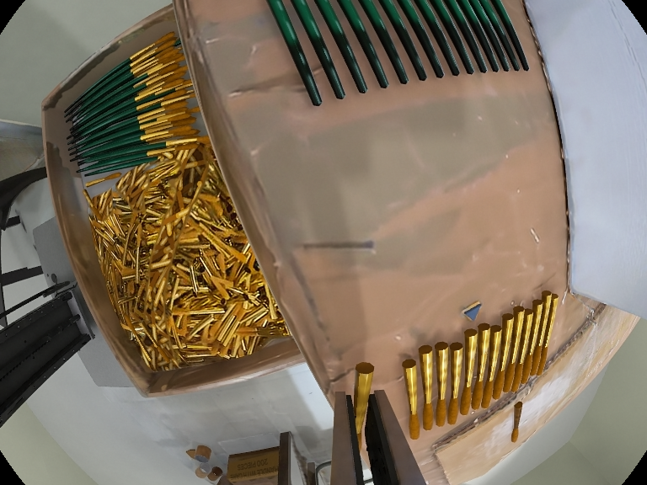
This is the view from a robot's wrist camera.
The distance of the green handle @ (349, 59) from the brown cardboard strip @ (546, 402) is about 27.1 cm.
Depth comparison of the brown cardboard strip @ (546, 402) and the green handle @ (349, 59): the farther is the brown cardboard strip.
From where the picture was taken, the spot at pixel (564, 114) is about 8.9 cm away.
